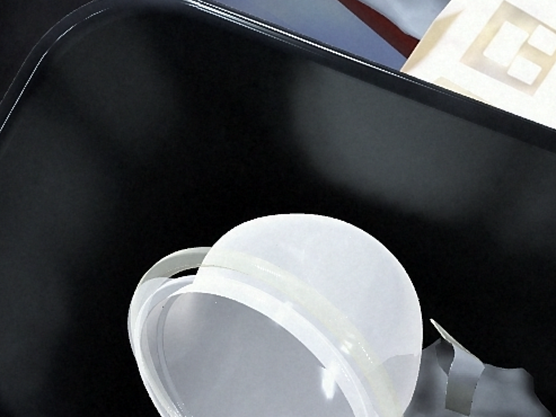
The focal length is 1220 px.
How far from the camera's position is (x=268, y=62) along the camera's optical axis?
1.058 feet

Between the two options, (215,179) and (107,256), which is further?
(215,179)

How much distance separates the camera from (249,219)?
0.460 meters

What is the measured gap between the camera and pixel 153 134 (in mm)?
385

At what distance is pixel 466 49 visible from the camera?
623 millimetres

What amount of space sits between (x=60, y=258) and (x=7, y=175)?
5.1 cm

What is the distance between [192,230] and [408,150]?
13.6 centimetres

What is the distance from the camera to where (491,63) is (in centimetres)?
61.7

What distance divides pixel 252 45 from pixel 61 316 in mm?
117

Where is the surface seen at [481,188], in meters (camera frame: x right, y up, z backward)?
(0.056, 0.005, -0.335)

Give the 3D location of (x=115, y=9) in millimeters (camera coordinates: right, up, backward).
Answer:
(-42, 52, -320)

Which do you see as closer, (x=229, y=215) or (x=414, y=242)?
(x=414, y=242)

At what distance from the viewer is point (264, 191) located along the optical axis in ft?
1.449

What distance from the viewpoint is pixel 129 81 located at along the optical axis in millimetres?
354

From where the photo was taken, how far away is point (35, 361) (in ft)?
1.222

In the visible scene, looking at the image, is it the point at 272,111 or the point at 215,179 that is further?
the point at 215,179

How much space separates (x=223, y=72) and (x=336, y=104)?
3.9 cm
